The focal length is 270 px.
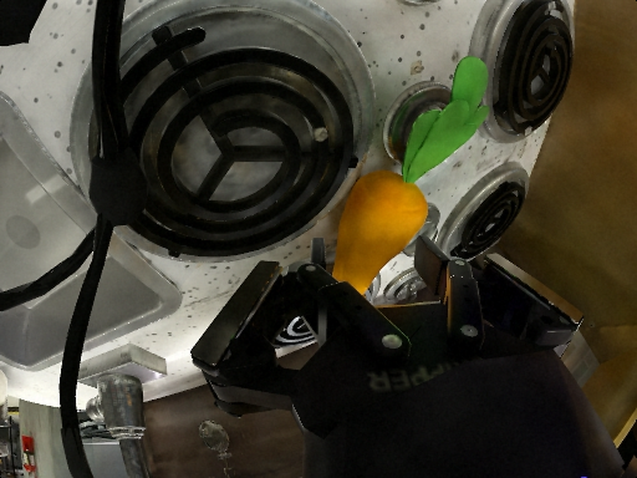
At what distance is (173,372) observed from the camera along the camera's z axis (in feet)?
0.814

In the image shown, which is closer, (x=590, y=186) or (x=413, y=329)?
(x=413, y=329)

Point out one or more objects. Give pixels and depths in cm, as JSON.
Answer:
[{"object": "tap spout", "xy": [128, 447], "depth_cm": 14.1}, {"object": "hob knob", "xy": [414, 283], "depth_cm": 27.2}, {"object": "carrot plush toy", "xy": [380, 207], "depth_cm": 13.1}]

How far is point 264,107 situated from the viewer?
0.096 meters

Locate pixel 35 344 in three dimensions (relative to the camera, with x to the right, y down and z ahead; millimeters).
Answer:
(-288, 107, 155)

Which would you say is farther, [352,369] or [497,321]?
[497,321]

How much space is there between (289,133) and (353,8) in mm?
60

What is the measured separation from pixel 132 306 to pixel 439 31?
0.255 meters

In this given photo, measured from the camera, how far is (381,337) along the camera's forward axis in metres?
0.073

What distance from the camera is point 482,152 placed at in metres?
0.178

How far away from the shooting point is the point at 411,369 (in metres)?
0.068

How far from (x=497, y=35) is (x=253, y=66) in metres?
0.125

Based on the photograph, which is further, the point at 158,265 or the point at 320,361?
the point at 158,265

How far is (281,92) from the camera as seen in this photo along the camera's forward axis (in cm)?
8.3

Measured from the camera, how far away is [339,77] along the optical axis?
0.097m

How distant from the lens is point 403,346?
2.72 inches

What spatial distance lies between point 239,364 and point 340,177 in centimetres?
8.7

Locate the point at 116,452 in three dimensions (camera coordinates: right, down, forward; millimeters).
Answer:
(-1214, 1281, 958)
